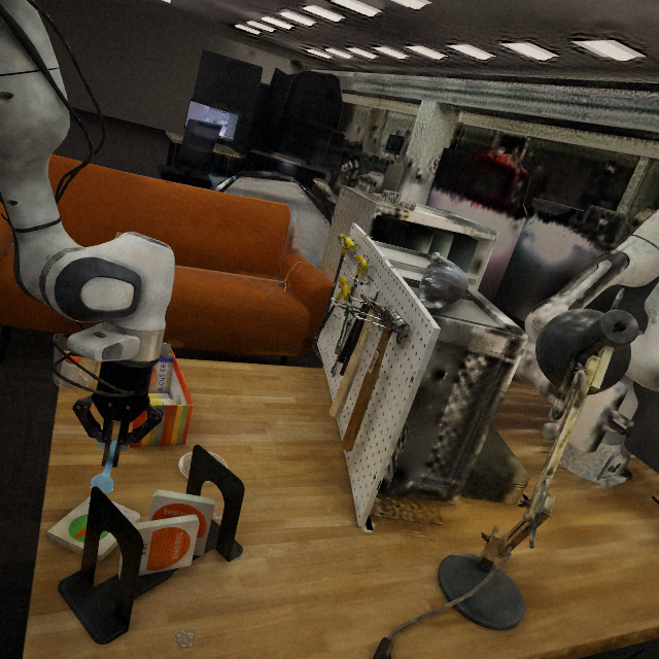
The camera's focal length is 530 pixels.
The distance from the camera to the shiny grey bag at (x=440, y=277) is 1.158 m.
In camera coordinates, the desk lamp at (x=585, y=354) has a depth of 0.839 m.
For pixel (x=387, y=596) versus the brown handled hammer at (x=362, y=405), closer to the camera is pixel (x=387, y=596).
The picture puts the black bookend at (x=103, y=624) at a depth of 0.674 m.
